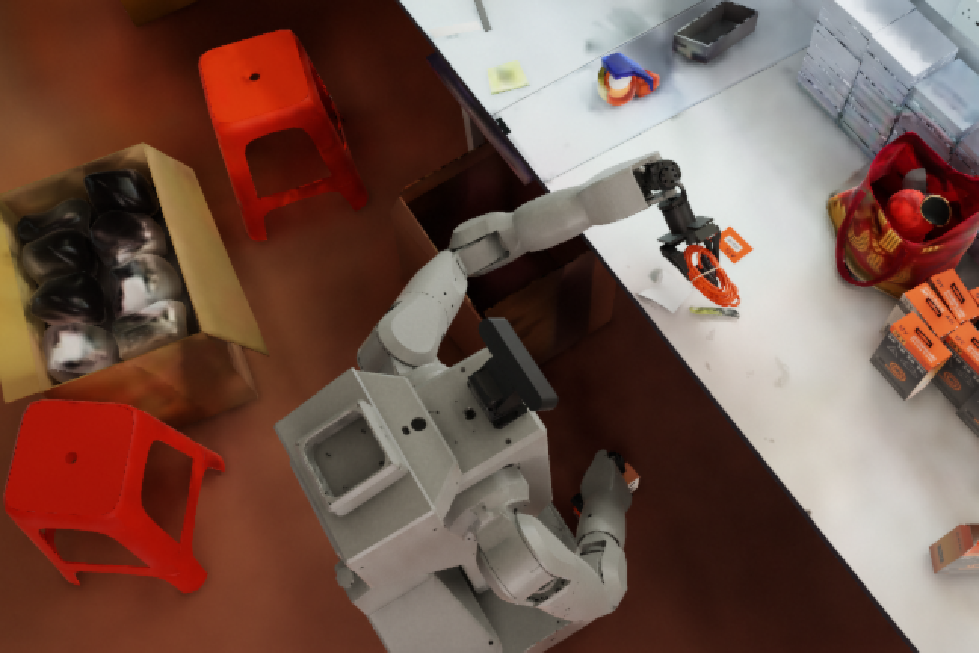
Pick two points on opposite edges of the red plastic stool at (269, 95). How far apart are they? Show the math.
True span ~ 47.0 cm
Edges: (251, 38), (302, 197)
Span in pixels = sqrt((302 - 251)**2 + (197 - 38)**2) = 167 px
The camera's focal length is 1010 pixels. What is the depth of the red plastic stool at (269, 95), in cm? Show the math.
Depth = focal length * true span / span in pixels = 1010 * 47.0 / 167 = 284.3 cm
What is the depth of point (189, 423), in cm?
287.1
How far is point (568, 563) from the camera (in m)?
1.701
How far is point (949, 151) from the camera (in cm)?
199.6
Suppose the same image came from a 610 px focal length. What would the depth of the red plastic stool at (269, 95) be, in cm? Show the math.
Depth = focal length * true span / span in pixels = 610 * 47.0 / 167 = 171.7 cm
